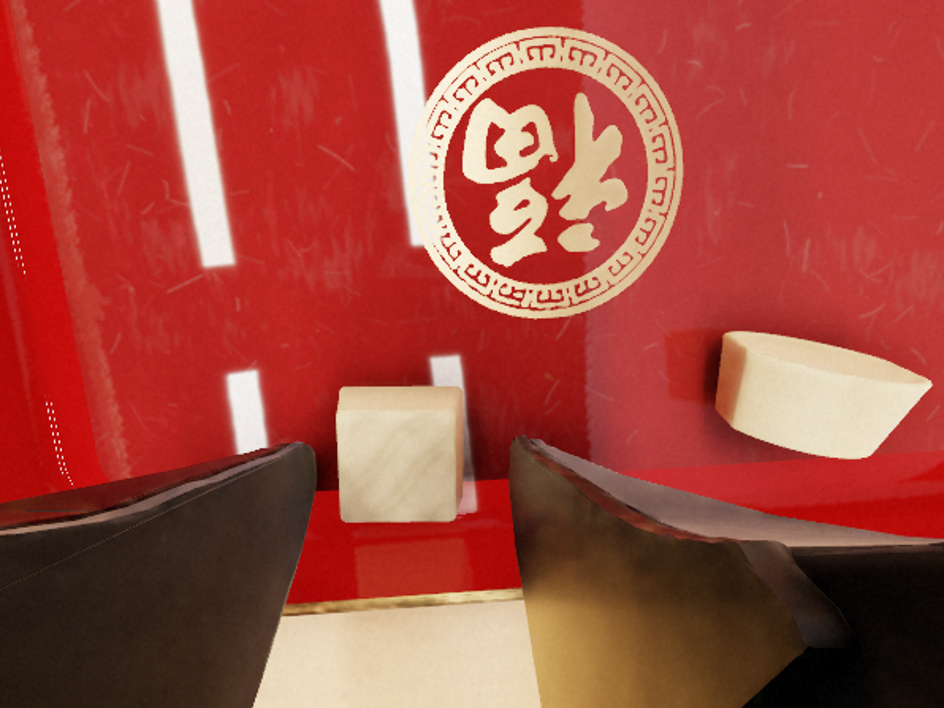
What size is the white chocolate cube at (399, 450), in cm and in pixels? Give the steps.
Actual span ~ 2.7 cm
Edge pixels: (399, 386), (399, 521)
Apparent span = 521 - 386 = 135 px
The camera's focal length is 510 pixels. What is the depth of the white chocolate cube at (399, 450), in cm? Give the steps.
Depth = focal length * actual span / apparent span = 510 * 2.7 / 135 = 10.2 cm
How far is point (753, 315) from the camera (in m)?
0.11
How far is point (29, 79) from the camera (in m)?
0.10
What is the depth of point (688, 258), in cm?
10.7
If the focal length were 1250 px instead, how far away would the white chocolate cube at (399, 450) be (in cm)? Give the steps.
Depth = focal length * actual span / apparent span = 1250 * 2.7 / 135 = 25.0 cm
